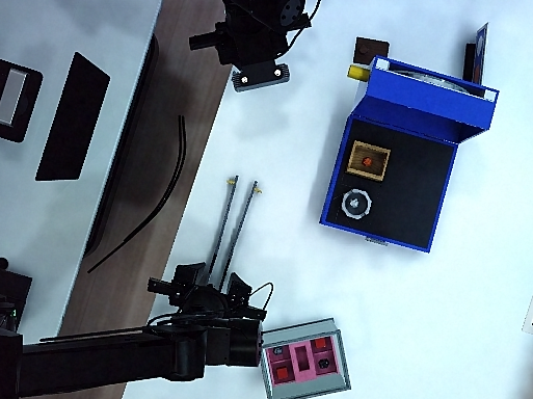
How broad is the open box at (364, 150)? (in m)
~0.06 m
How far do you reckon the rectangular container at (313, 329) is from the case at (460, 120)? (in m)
~0.37 m
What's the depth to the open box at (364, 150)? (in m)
~1.28 m
